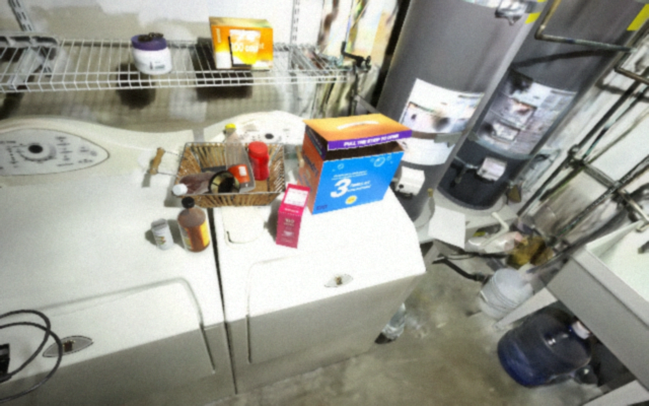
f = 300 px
What size is the blue water jug at pixel (528, 354) along its longest edge?
A. 30 inches B. 8 inches C. 20 inches D. 13 inches
-> C.
I want to know how far the yellow capped bottle at pixel (243, 172) is from the camera.
A. 19 inches B. 78 inches C. 39 inches
-> C.
For my depth test, please say which of the blue water jug at pixel (528, 354) and the amber bottle at pixel (192, 239) is the farther object.
A. the amber bottle B. the blue water jug
-> B.
